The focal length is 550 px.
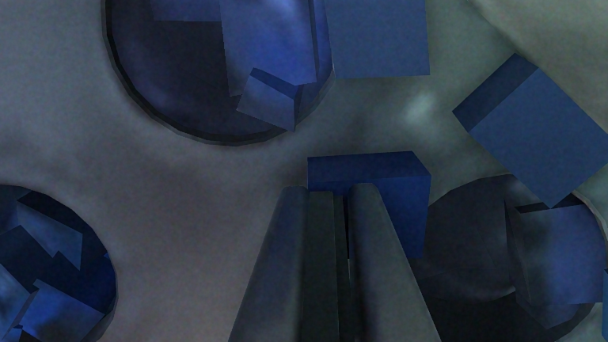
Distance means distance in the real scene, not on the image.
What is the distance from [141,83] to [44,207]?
0.028 m

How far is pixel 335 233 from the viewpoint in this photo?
0.206 ft

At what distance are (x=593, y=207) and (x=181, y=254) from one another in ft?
0.212

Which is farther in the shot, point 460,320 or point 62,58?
point 460,320

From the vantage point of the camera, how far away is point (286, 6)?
7.1 centimetres

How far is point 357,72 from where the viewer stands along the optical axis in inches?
2.66

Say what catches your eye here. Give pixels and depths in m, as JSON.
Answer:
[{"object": "small blue block", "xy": [549, 156], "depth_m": 0.070}]

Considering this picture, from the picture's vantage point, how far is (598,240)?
0.087 meters

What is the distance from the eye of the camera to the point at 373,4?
0.065m

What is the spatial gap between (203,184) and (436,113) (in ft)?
0.120

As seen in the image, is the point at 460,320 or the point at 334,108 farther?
the point at 460,320

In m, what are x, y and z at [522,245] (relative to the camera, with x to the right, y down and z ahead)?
(0.036, 0.012, 0.090)

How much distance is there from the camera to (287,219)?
6.3 cm

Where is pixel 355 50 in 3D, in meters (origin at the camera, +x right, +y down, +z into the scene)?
(0.006, -0.015, 0.067)

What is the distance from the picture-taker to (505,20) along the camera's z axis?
7.0cm

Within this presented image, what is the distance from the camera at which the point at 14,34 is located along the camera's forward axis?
0.078 m
